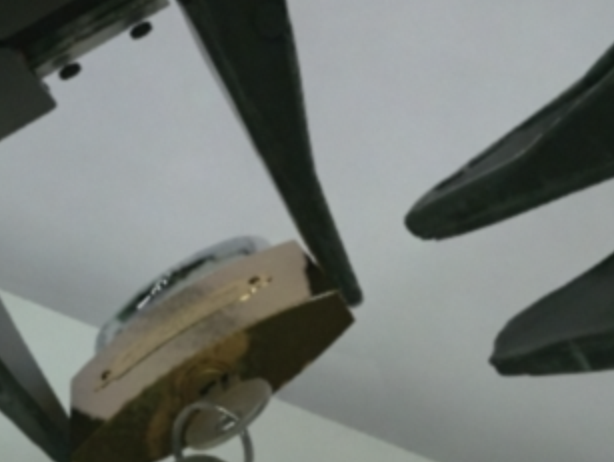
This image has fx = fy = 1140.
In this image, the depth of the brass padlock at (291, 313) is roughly 24.0 cm.
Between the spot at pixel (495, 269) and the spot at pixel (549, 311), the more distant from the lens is the spot at pixel (495, 269).
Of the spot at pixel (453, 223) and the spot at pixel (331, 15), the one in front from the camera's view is the spot at pixel (453, 223).
